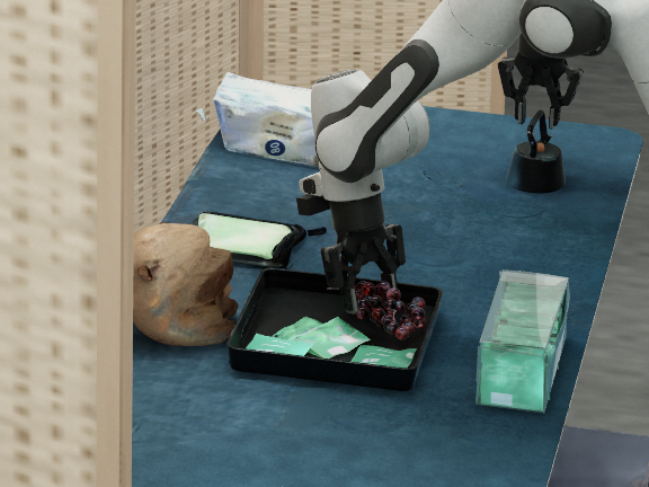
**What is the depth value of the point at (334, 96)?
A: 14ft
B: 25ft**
A

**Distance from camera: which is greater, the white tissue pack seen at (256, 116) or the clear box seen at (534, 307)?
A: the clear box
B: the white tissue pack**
B

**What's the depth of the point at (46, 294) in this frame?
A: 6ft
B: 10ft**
B

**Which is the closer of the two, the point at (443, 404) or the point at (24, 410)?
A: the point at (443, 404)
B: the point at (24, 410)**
B

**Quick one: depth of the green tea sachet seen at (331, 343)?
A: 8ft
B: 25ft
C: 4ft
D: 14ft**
D

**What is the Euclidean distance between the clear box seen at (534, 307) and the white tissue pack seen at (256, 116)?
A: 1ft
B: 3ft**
B

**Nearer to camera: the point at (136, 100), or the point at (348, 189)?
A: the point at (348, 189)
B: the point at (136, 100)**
A

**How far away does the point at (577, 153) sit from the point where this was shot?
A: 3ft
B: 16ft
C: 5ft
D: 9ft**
B

